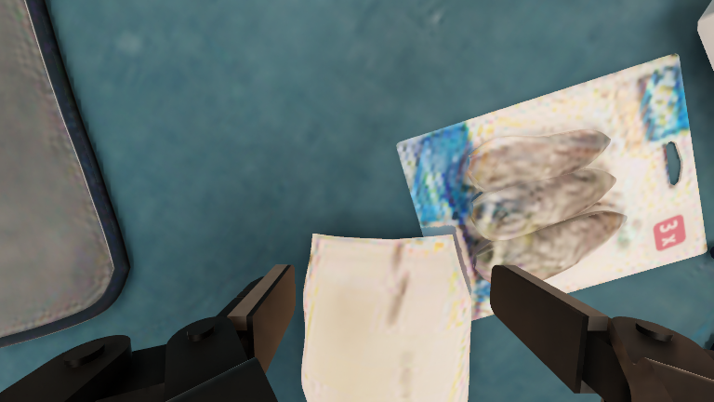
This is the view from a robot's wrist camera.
Q: How far does point (392, 306) sit to either side of the jaws?
A: 4 mm to the right.
Q: How do I get my jaws over to point (80, 121)? Need all three directions.
A) 181 mm to the left, 80 mm up, 37 mm forward B) 181 mm to the right, 80 mm up, 37 mm forward C) 181 mm to the left, 80 mm down, 37 mm forward D) 181 mm to the right, 80 mm down, 37 mm forward
A: A
Q: How far in front of the end effector tip, along its axis, is point (59, 221)?
A) 21 mm B) 36 mm
A: B
Q: Tool tip moves 30 mm along its heading. Still short of point (392, 306) afterwards?
A) Yes B) No
A: B
Q: Sideways move to line up with point (59, 221), please.
A) 201 mm to the right B) 201 mm to the left
A: B
Q: To aim at point (392, 306), must I shift up or down in what my camera sees?
A) down B) up
A: A
